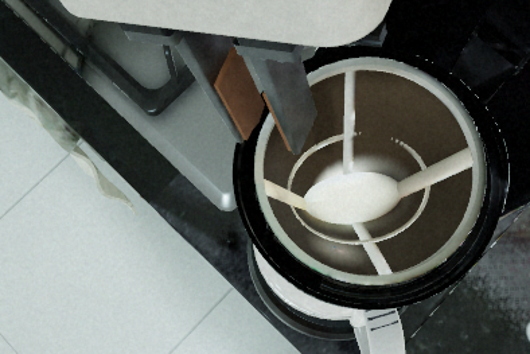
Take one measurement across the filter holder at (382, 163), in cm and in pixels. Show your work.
Physical size: about 12.6 cm
Edge pixels: (291, 252), (451, 92)
Size in the image = sqrt((451 - 291)^2 + (252 - 92)^2) = 226 px
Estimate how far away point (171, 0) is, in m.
0.231
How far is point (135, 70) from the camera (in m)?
0.697
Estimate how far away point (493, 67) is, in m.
0.373
